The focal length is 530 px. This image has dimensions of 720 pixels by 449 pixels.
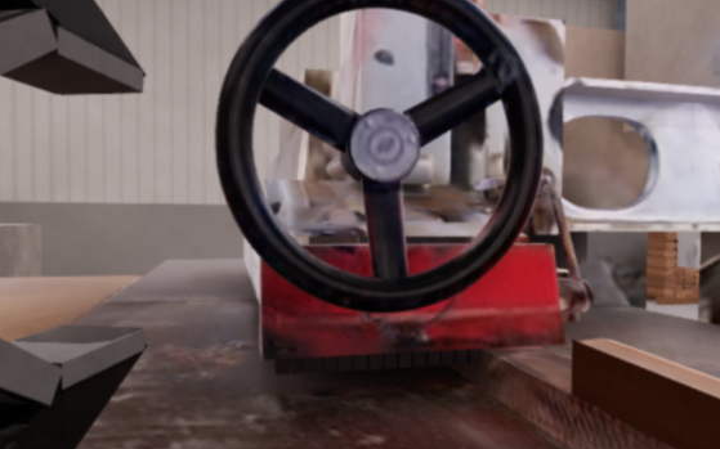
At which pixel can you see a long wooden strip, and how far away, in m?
[625,375], 0.280 m

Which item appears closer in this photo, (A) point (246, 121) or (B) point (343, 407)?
(A) point (246, 121)

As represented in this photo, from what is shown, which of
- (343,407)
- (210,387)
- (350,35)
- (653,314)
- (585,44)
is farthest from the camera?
(585,44)

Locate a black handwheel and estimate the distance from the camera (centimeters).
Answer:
(381, 142), 36.4 centimeters

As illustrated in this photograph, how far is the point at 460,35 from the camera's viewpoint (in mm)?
365

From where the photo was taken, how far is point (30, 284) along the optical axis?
43.69 inches

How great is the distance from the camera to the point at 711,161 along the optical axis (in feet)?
2.291

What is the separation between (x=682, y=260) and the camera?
1.049 m

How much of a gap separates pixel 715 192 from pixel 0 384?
0.807 meters

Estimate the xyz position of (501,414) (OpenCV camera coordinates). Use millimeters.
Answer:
(101, 137, 378)

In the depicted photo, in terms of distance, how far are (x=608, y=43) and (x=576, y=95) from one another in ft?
1.502

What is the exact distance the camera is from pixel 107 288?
1062 millimetres

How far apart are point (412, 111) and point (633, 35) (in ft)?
2.519

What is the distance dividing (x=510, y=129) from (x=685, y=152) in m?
0.442

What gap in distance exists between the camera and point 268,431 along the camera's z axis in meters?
0.342

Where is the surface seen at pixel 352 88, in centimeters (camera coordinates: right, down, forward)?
(-0.9, -14.7, 57.3)

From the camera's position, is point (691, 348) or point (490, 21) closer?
point (490, 21)

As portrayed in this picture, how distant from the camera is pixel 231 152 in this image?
320mm

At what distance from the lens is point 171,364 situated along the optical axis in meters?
0.494
